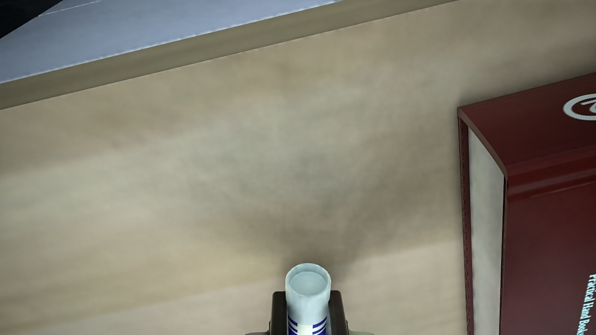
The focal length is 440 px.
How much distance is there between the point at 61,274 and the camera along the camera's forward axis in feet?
0.638

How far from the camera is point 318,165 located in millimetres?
174

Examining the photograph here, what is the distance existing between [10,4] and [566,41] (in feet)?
3.602

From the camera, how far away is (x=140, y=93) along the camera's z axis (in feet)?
0.494

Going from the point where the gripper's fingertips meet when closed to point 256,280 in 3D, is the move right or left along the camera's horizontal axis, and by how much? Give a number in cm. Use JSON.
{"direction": "left", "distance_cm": 2.4}

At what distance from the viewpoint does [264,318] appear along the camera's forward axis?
223mm

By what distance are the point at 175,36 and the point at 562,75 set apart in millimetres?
152

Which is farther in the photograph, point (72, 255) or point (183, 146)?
point (72, 255)

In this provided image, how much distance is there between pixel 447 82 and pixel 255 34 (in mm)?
72

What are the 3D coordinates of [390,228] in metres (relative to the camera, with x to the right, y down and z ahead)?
(0.042, 0.027, 0.196)

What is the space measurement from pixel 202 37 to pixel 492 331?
182mm

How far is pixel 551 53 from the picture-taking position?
155mm

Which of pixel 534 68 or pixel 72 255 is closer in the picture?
pixel 534 68

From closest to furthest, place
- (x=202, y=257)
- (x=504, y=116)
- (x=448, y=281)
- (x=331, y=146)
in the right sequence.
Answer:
1. (x=504, y=116)
2. (x=331, y=146)
3. (x=202, y=257)
4. (x=448, y=281)

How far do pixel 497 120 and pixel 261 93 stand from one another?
0.267 feet

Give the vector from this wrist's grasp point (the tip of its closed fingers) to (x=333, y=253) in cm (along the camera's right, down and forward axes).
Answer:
(1.2, -2.4, 0.8)

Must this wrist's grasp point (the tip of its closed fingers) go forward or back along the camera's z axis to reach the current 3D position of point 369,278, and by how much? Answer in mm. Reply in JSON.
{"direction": "forward", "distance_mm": 20}

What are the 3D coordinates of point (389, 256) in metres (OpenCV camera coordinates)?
(0.043, 0.042, 0.205)

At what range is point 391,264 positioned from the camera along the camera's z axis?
8.21 inches

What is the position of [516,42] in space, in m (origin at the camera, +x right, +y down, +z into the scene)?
(0.076, -0.043, 0.152)

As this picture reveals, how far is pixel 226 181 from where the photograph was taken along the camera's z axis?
174 mm

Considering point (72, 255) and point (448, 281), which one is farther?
point (448, 281)

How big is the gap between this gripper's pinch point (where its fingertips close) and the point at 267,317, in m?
0.038

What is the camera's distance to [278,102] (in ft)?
0.515

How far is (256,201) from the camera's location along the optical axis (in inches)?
7.12

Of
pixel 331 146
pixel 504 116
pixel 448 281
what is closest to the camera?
pixel 504 116

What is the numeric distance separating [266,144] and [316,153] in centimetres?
2.0
